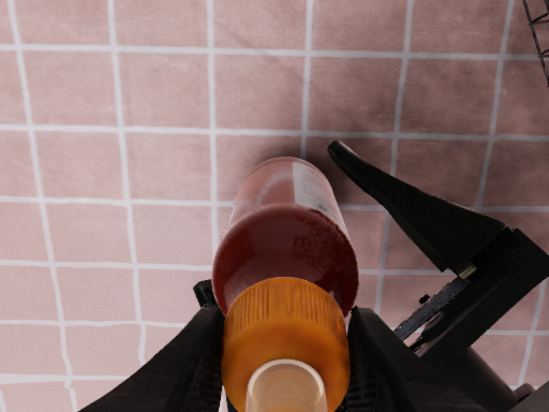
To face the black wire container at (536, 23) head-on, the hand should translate 0.093 metres to the right and 0.086 metres up.
